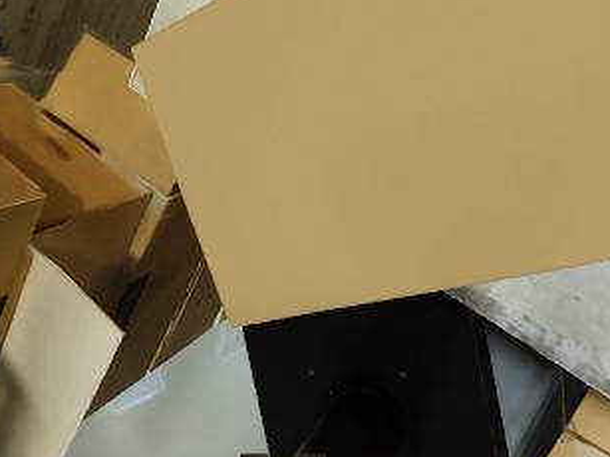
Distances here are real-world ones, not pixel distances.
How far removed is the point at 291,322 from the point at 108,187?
0.565 m

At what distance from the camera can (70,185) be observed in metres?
0.848

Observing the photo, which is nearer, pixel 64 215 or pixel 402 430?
pixel 64 215

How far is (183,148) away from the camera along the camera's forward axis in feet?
1.899

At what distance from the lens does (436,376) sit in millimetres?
1223

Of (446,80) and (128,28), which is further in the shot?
(128,28)

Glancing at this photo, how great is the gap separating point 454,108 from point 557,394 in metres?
1.135

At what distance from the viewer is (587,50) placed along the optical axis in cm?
42.4

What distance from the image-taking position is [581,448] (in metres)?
1.260

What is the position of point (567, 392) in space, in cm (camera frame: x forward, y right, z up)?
(134.8, 52.7, -32.4)

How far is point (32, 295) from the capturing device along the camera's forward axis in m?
0.731

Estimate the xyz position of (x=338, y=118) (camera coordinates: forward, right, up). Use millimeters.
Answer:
(508, 27, 91)

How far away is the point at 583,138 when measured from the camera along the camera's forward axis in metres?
0.440

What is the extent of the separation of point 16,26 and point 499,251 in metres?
0.975

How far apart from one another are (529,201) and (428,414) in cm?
86.9

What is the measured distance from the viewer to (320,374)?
132.8cm

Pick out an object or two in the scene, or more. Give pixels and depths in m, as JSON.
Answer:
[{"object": "brown cardboard box", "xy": [539, 80], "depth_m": 0.440}, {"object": "carton", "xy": [201, 301], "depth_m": 1.392}]

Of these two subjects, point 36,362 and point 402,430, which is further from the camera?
point 402,430
